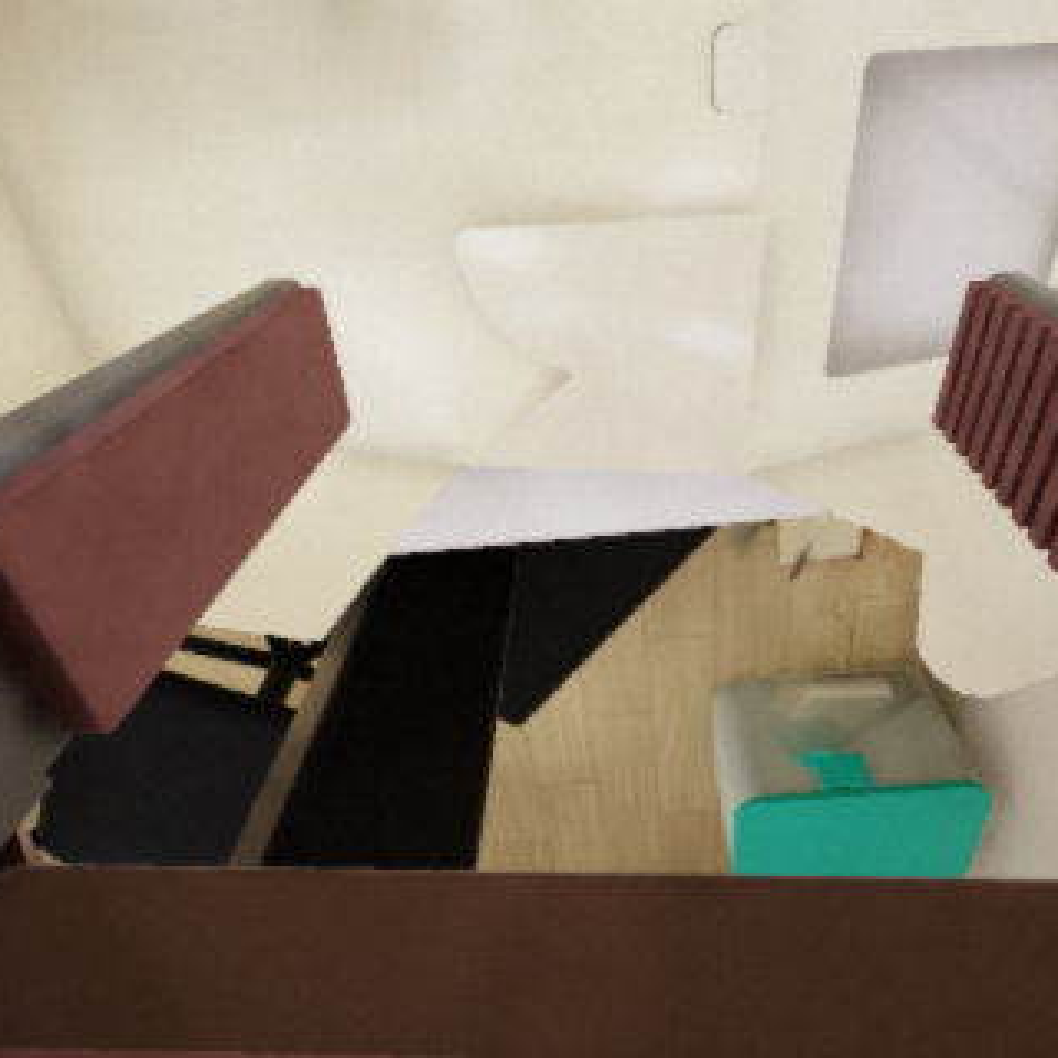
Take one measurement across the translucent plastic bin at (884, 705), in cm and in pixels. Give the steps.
Actual size ≈ 46.7 cm
Opposite edges: (717, 776), (935, 703)
Apparent size = √((935 − 717)² + (776 − 703)²) = 230 px
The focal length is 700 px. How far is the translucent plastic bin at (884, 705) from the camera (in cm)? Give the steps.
Depth = focal length × actual size ÷ apparent size = 700 × 46.7 ÷ 230 = 142.1 cm
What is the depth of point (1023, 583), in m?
0.189
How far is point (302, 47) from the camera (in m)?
0.169
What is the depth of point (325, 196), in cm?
18.4
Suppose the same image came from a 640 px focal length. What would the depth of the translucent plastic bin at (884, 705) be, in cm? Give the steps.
Depth = focal length × actual size ÷ apparent size = 640 × 46.7 ÷ 230 = 129.9 cm
